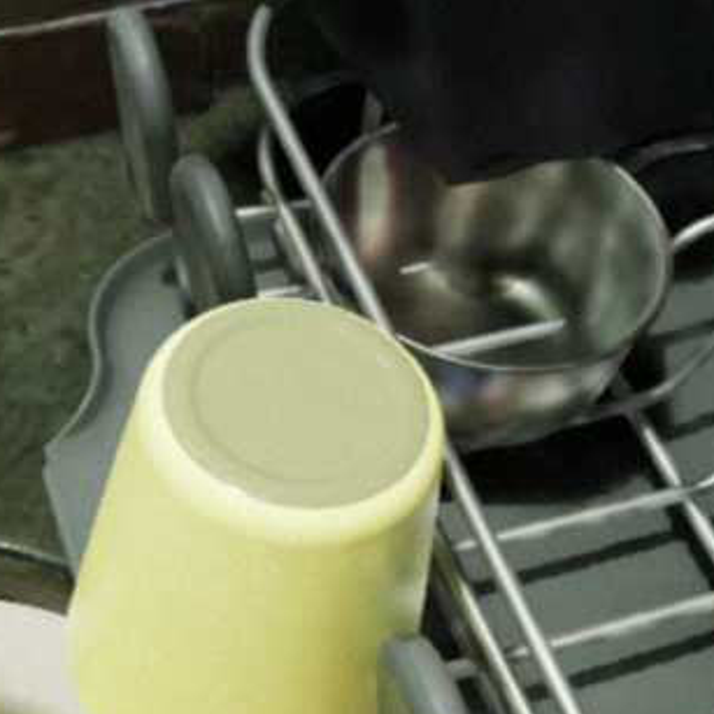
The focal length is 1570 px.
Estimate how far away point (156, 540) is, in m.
0.283
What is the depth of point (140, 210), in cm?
43.1
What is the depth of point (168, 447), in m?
0.275
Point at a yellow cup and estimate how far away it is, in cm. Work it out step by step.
Pixel: (203, 622)
Edges: (102, 499), (422, 601)
Size in the image = sqrt((422 - 102)^2 + (601 - 499)^2) = 336 px
True size ≈ 6.5 cm
Distance = focal length * true size / size in the image = 1570 * 6.5 / 336 = 30.4 cm
